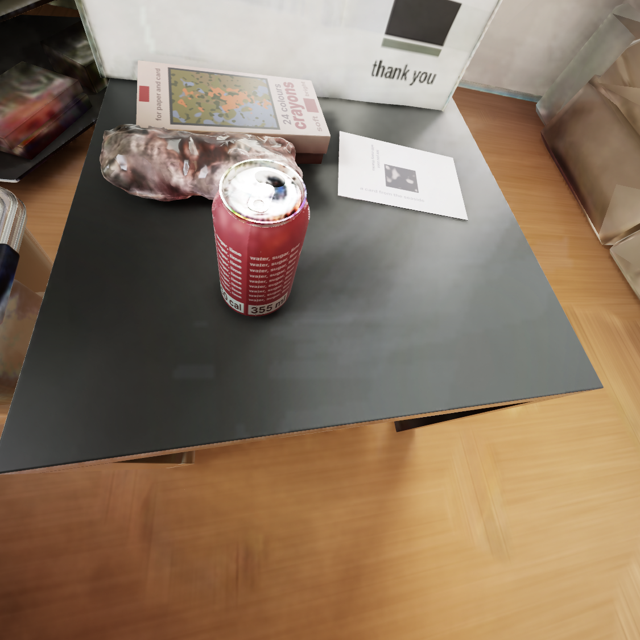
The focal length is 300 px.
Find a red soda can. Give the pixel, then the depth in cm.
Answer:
(249, 229), 18.2 cm

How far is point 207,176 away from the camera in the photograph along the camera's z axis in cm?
28.9

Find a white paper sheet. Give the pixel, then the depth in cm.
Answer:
[364,172], 39.6 cm

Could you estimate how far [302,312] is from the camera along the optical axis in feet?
0.970

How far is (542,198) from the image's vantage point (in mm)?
1225

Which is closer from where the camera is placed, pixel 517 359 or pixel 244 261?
pixel 244 261

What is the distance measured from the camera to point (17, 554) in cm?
54.4

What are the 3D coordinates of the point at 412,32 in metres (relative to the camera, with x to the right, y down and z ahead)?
(0.131, -0.406, 0.394)

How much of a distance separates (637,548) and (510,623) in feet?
1.328

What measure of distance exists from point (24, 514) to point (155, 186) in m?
0.645

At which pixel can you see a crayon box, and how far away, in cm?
(296, 123), 34.2 cm

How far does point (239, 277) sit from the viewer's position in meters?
0.221

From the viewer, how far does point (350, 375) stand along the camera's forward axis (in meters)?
0.279

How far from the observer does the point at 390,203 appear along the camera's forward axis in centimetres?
38.1

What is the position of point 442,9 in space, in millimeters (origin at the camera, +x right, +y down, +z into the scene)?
(166, -422, 376)

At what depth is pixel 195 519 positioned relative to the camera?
602 mm

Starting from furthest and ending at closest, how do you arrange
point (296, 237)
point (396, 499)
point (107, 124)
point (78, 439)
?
point (396, 499) → point (107, 124) → point (78, 439) → point (296, 237)

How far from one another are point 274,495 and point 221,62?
2.433ft

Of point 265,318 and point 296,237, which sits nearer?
point 296,237

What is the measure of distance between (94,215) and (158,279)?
0.095 m
